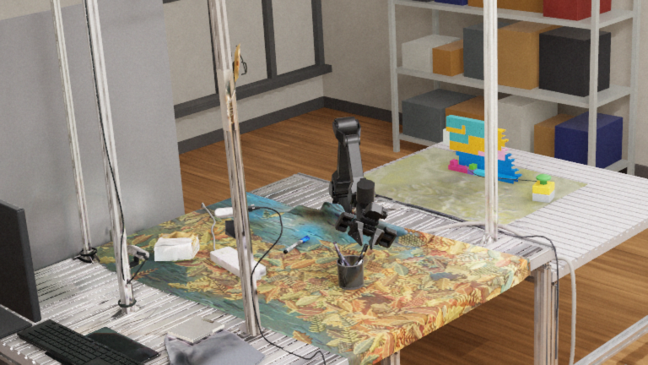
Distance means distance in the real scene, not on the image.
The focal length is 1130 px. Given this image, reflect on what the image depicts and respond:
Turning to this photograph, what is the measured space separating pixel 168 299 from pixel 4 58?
90.1cm

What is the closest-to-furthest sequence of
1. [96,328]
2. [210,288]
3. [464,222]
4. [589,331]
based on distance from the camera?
[96,328] < [210,288] < [464,222] < [589,331]

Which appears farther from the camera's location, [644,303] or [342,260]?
[644,303]

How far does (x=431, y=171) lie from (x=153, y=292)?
1604 mm

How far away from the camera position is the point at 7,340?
3.26m

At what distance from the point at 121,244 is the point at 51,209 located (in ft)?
1.84

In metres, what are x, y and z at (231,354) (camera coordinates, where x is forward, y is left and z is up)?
(3.074, 0.251, -0.466)

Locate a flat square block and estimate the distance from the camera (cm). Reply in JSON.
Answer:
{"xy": [199, 323], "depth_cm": 325.5}

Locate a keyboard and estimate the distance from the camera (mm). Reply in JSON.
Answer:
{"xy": [49, 341], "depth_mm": 3184}

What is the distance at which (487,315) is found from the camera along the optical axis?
15.993ft

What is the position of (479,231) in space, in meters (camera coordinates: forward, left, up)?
(3.817, -0.524, -0.166)

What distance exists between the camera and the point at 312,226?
3.90 metres

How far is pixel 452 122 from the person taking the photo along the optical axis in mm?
4672

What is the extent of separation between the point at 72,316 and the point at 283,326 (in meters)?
0.65

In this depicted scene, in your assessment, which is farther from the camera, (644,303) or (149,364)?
(644,303)

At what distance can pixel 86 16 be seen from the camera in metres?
3.06

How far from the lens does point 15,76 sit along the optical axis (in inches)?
139.57

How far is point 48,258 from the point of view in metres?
3.77

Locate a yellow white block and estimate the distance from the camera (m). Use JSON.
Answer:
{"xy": [544, 188], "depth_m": 4.286}

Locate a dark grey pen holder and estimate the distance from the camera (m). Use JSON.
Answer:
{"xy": [353, 273], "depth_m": 3.420}

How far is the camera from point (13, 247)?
305.7cm
